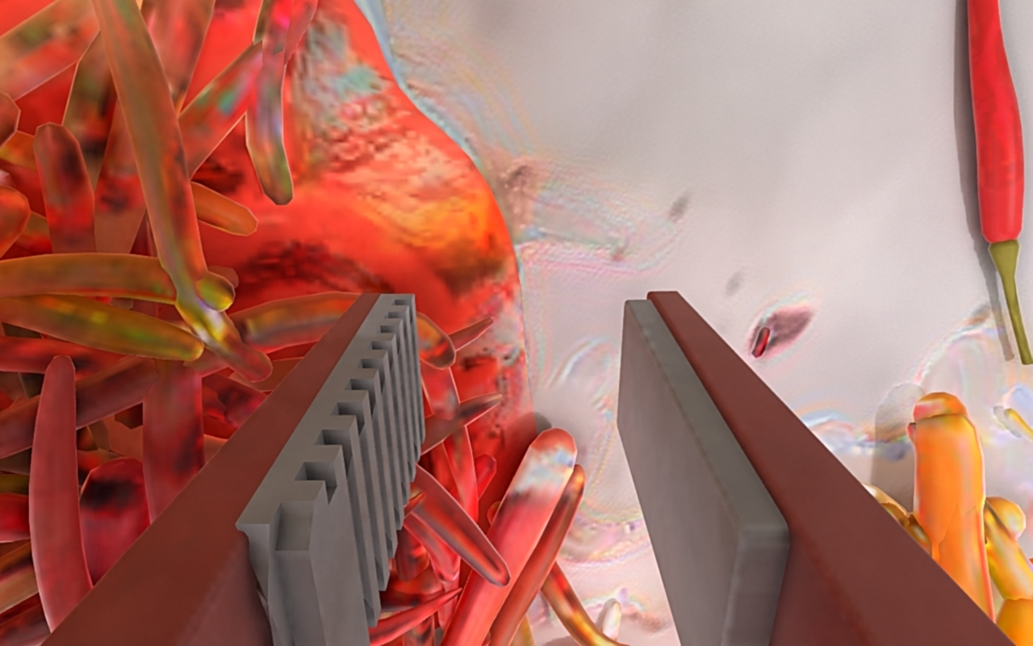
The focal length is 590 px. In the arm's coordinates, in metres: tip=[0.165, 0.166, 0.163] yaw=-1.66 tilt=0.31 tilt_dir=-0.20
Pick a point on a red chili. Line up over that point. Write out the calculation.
Red chili: at (991, 177)
Spot straight below the gripper: (508, 321)
Error right in the image ~ 0.117 m
Error up in the image ~ 0.034 m
Image right, in the arm's axes = (cos(yaw), sin(yaw)) = (cos(-1.66), sin(-1.66)) = (-0.089, -0.996)
Image up, in the arm's axes = (-sin(yaw), cos(yaw)) = (0.996, -0.089)
Move = error right * image right + error up * image up = 0.117 * (-0.089, -0.996) + 0.034 * (0.996, -0.089) = (0.023, -0.120) m
New position = tip + move = (0.165, 0.166) + (0.023, -0.120) = (0.188, 0.046) m
Length of the move = sqrt(0.023**2 + (-0.120)**2) = 0.122 m
Lined up to begin with (within 0.02 m)? 0.122 >= 0.02, so no
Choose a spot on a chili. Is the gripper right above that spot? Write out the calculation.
Chili: at (534, 488)
Spot straight below the gripper: (508, 321)
Error right in the image ~ 0.005 m
Error up in the image ~ -0.038 m
Image right, in the arm's axes = (cos(yaw), sin(yaw)) = (cos(-1.66), sin(-1.66)) = (-0.089, -0.996)
Image up, in the arm's axes = (-sin(yaw), cos(yaw)) = (0.996, -0.089)
Move = error right * image right + error up * image up = 0.005 * (-0.089, -0.996) + (-0.038) * (0.996, -0.089) = (-0.038, -0.002) m
New position = tip + move = (0.165, 0.166) + (-0.038, -0.002) = (0.127, 0.164) m
Length of the move = sqrt((-0.038)**2 + (-0.002)**2) = 0.038 m
Lined up (within 0.02 m)? 0.038 >= 0.02, so no
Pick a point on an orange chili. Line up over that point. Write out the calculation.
Orange chili: at (1001, 506)
Spot straight below the gripper: (508, 321)
Error right in the image ~ 0.120 m
Error up in the image ~ -0.047 m
Image right, in the arm's axes = (cos(yaw), sin(yaw)) = (cos(-1.66), sin(-1.66)) = (-0.089, -0.996)
Image up, in the arm's axes = (-sin(yaw), cos(yaw)) = (0.996, -0.089)
Move = error right * image right + error up * image up = 0.120 * (-0.089, -0.996) + (-0.047) * (0.996, -0.089) = (-0.057, -0.115) m
New position = tip + move = (0.165, 0.166) + (-0.057, -0.115) = (0.108, 0.051) m
Length of the move = sqrt((-0.057)**2 + (-0.115)**2) = 0.128 m
Lined up to begin with (within 0.02 m)? 0.128 >= 0.02, so no
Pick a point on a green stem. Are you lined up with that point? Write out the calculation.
Green stem: at (1007, 270)
Spot straight below the gripper: (508, 321)
Error right in the image ~ 0.125 m
Error up in the image ~ 0.011 m
Image right, in the arm's axes = (cos(yaw), sin(yaw)) = (cos(-1.66), sin(-1.66)) = (-0.089, -0.996)
Image up, in the arm's axes = (-sin(yaw), cos(yaw)) = (0.996, -0.089)
Move = error right * image right + error up * image up = 0.125 * (-0.089, -0.996) + 0.011 * (0.996, -0.089) = (0.000, -0.125) m
New position = tip + move = (0.165, 0.166) + (0.000, -0.125) = (0.165, 0.041) m
Length of the move = sqrt(0.000**2 + (-0.125)**2) = 0.125 m
Lined up (within 0.02 m)? 0.125 >= 0.02, so no
